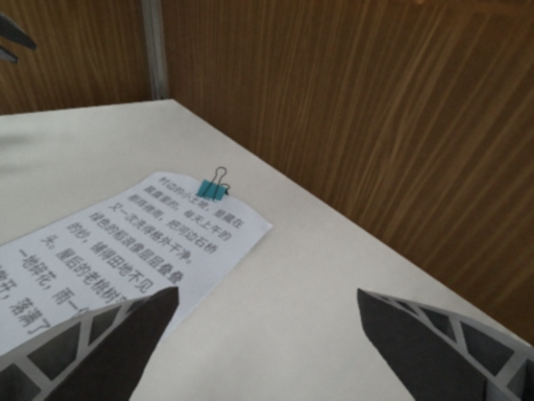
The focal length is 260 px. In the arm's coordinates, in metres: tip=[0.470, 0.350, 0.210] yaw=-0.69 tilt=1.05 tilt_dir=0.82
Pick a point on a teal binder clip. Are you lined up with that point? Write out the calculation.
Teal binder clip: at (207, 187)
Where the gripper would land if lowered vertically: below the picture
Gap right in the picture ≈ -0.070 m
Gap up in the picture ≈ 0.268 m
Picture right, in the arm's axes = (cos(yaw), sin(yaw)) = (cos(-0.69), sin(-0.69)) = (0.771, -0.637)
Picture up, in the arm's axes = (-sin(yaw), cos(yaw)) = (0.637, 0.771)
Move = gap right × picture right + gap up × picture up = -0.070 × (0.771, -0.637) + 0.268 × (0.637, 0.771) = (0.117, 0.251) m
New position = tip + move = (0.470, 0.350) + (0.117, 0.251) = (0.587, 0.601) m
Length of the move = √(0.117² + 0.251²) = 0.277 m
Lined up (within 0.02 m)? 0.277 ≥ 0.02, so no
